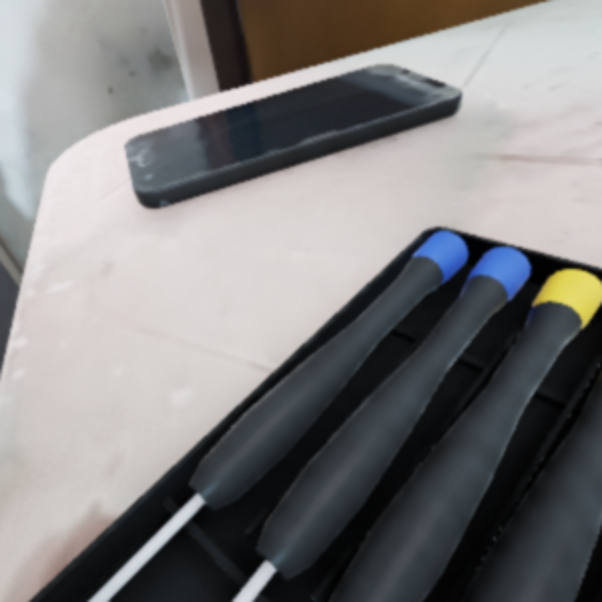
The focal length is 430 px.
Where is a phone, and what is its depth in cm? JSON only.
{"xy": [225, 161], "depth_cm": 17.1}
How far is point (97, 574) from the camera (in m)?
0.072
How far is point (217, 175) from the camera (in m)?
0.166
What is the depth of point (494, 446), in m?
0.067
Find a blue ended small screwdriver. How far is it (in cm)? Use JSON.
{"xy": [380, 428], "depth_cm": 7.1}
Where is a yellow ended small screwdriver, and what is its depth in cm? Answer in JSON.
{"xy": [418, 518], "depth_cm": 6.0}
